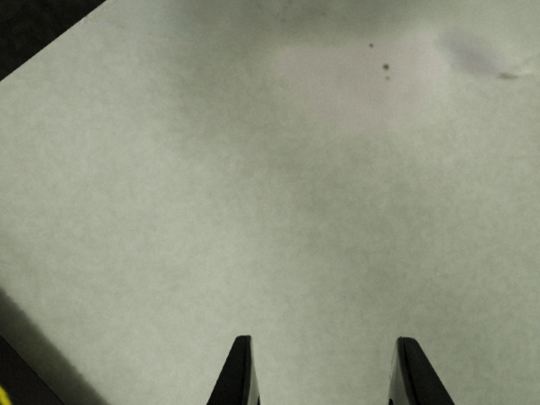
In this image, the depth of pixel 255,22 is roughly 0.277 m.
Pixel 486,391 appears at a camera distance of 0.284 m.
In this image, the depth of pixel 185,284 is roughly 0.278 m.
